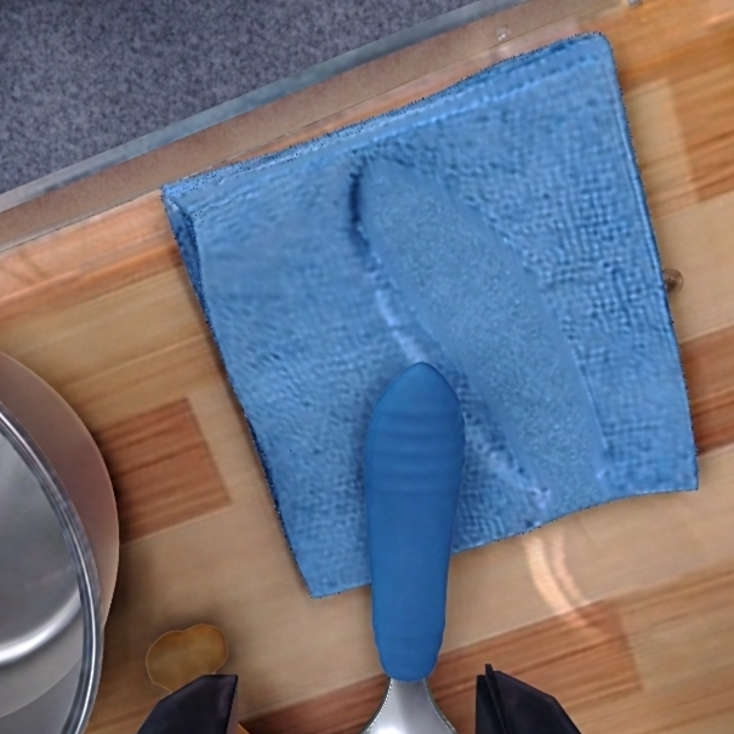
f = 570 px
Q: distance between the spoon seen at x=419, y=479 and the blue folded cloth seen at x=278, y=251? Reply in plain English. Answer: The distance is about 5.9 cm.
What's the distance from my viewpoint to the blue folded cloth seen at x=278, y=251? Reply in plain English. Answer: 12.4 cm, roughly.
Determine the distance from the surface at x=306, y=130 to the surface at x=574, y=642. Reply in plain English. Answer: Around 15.1 cm, point to point.
